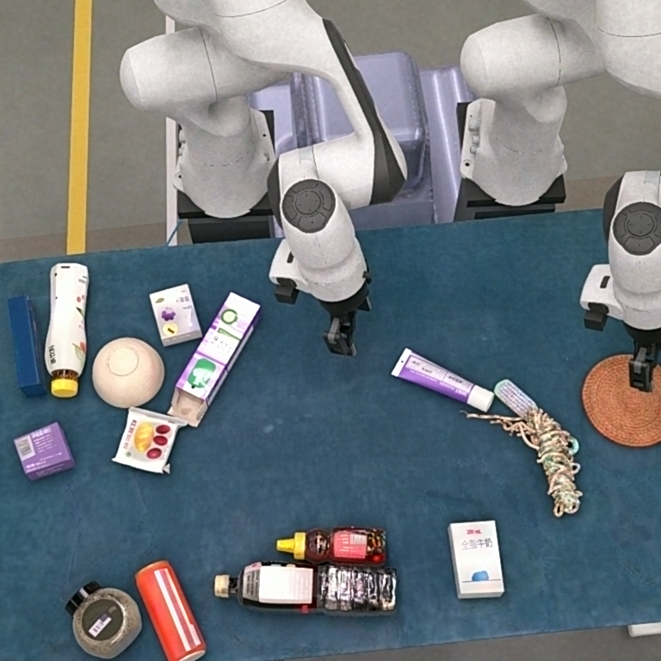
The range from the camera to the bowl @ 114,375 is 1.78 m.
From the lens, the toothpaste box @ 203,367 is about 1.80 m away.
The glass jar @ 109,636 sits 1.61 m from the camera.
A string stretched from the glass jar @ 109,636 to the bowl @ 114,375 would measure 0.40 m.
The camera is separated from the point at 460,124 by 2.01 m.
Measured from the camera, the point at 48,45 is 2.98 m away.
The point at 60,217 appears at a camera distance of 2.78 m.
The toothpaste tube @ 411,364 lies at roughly 1.83 m from the camera.
